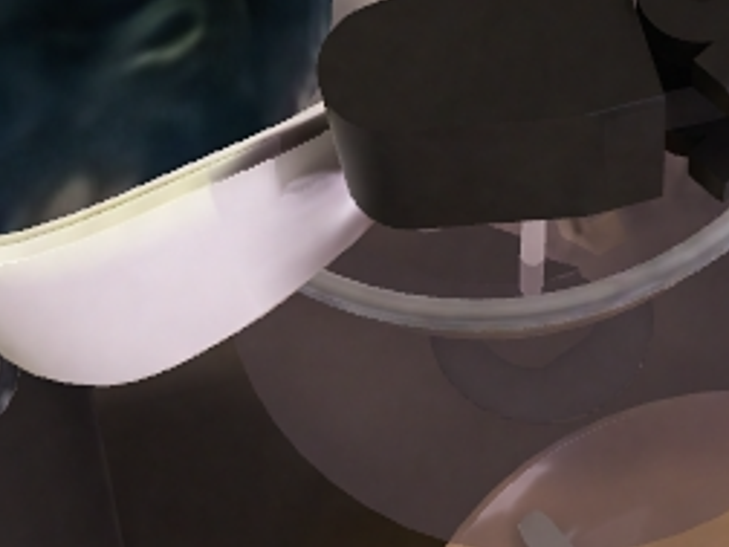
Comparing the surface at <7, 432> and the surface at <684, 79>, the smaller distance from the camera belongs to the surface at <684, 79>.
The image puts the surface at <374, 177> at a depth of 0.357 m.
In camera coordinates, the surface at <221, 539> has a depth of 0.760 m.
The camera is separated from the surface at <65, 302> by 0.393 m.
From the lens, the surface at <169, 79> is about 0.394 m away.
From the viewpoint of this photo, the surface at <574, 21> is 0.344 m away.
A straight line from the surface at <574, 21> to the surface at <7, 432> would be 0.357 m long.
